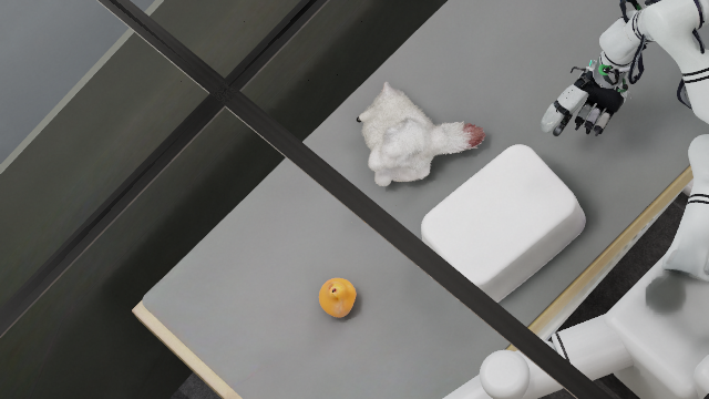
i need the depth for the white plush toy at pixel (393, 125) 442cm, roughly.
i need the depth for the white box at pixel (535, 216) 434cm, roughly.
i need the depth for the spot at pixel (36, 239) 434cm, roughly.
